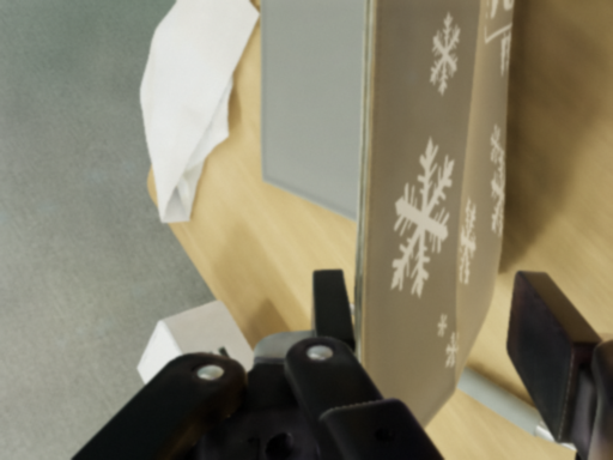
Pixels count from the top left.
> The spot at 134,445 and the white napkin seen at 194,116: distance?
about 39.6 centimeters
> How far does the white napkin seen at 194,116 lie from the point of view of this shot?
about 47.7 centimeters
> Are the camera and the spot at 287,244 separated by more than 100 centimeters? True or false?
false
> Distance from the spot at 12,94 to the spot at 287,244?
about 42.9 centimeters
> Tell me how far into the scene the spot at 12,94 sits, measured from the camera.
about 73.7 centimeters
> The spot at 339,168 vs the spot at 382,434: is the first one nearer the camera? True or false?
false
